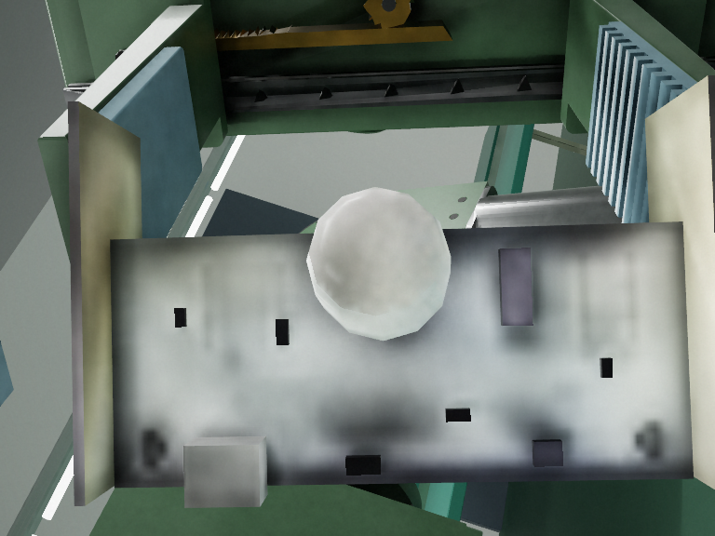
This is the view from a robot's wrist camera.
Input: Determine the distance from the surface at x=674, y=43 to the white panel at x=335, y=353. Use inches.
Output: Approximately 2.7 inches.
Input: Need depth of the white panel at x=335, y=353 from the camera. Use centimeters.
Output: Approximately 9.0 centimeters.
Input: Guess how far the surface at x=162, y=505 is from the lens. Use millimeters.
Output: Approximately 407 millimeters.
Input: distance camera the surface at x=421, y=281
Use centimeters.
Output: Approximately 6.5 centimeters.
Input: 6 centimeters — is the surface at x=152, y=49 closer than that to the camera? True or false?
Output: False.
